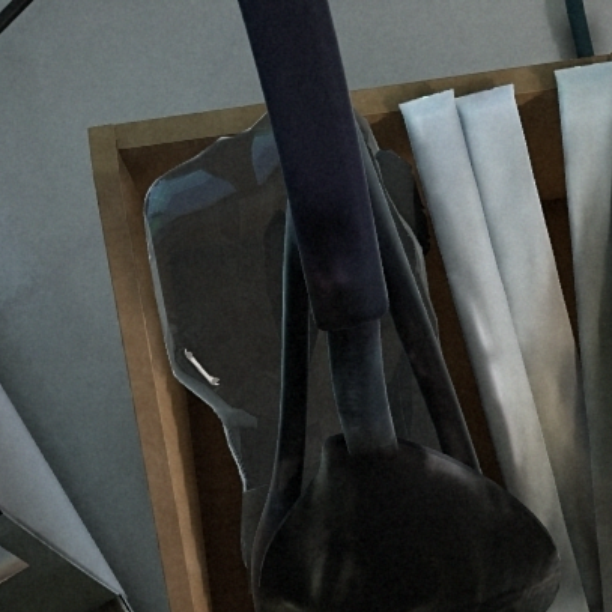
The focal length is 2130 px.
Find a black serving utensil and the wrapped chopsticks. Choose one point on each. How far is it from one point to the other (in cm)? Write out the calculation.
Black serving utensil: at (442, 573), depth ≈ 69.2 cm
Wrapped chopsticks: at (456, 205), depth ≈ 65.4 cm
Gap in the image plane ≈ 11.5 cm
Depth gap = 69.2 − 65.4 = 3.8 cm
Distance = √(gap in the image plane² + depth gap²) = √(11.5² + 3.8²) = 12.1 cm
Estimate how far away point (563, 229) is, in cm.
76.8
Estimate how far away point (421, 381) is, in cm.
65.6
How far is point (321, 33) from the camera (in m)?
0.53
